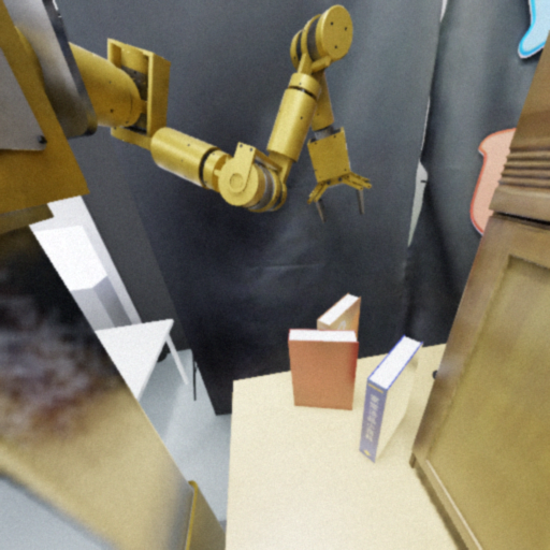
Prompt: At what distance from the camera does pixel <10, 62> appear? Round it. Write numbers in words.
Response: twenty-one centimetres

Prompt: Tell me how far into the scene the red book at <319, 361> sits, measured from the camera. Round it. Write numbers in words.
Response: fifty-five centimetres

Prompt: Camera distance of the blue book at <379, 404>? Round it. Write numbers in words.
Response: forty-three centimetres

Prompt: depth from camera for pixel <333, 292>
Round it. Write numbers in words.
Response: one hundred three centimetres

Prompt: Camera-to-pixel <208, 335> range? Round it. Write numbers in words.
Response: one hundred eleven centimetres

Prompt: Give the depth of pixel <545, 351> relative to the camera. Round it. Write numbers in words.
Response: twenty-two centimetres

